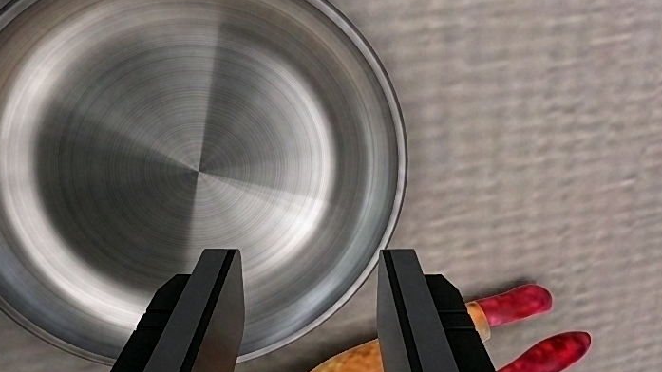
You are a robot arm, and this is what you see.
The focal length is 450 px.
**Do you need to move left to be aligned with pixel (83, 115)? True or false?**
true

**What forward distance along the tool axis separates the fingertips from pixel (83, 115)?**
~2.3 in

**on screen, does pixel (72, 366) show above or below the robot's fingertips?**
below

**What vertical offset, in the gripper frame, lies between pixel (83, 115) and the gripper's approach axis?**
up: 0.9 in

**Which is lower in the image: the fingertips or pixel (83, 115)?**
the fingertips

